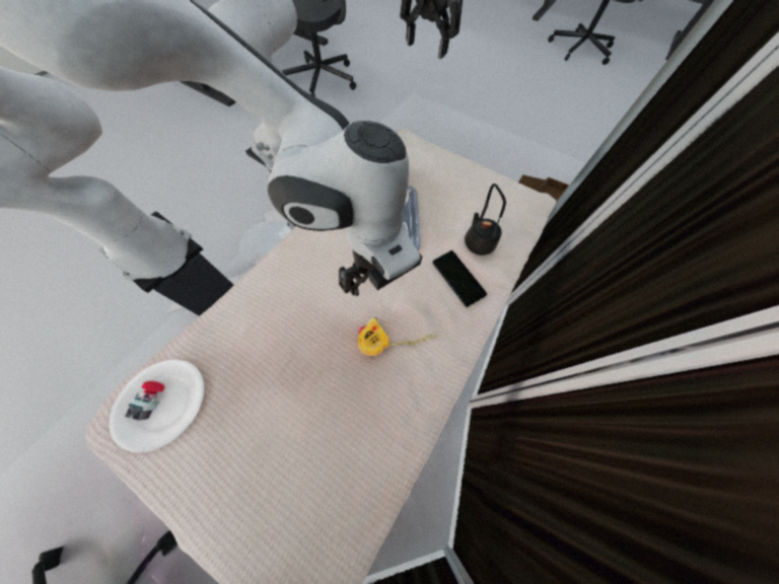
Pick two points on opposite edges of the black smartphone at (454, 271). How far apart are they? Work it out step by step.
Real size ≈ 16.0 cm
Edge pixels: (442, 255), (477, 301)
Size in pixels = √((477 − 442)² + (301 − 255)²) = 58 px
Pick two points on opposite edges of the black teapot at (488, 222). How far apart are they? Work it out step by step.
Real size ≈ 18.0 cm
Edge pixels: (475, 254), (502, 191)
Size in pixels = √((502 − 475)² + (254 − 191)²) = 69 px
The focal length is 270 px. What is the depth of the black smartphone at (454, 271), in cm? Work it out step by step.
Distance from the camera = focal length × real size ÷ size in pixels = 270 × 16.0 ÷ 58 = 74.5 cm
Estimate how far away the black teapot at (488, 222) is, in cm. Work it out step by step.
Distance from the camera = focal length × real size ÷ size in pixels = 270 × 18.0 ÷ 69 = 70.4 cm
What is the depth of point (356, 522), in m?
0.505
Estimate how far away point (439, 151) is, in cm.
95.4
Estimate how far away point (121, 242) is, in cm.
59.3
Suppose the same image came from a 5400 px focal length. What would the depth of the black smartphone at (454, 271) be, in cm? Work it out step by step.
Distance from the camera = focal length × real size ÷ size in pixels = 5400 × 16.0 ÷ 58 = 1489.7 cm
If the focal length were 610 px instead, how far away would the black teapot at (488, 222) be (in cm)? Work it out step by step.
Distance from the camera = focal length × real size ÷ size in pixels = 610 × 18.0 ÷ 69 = 159.1 cm
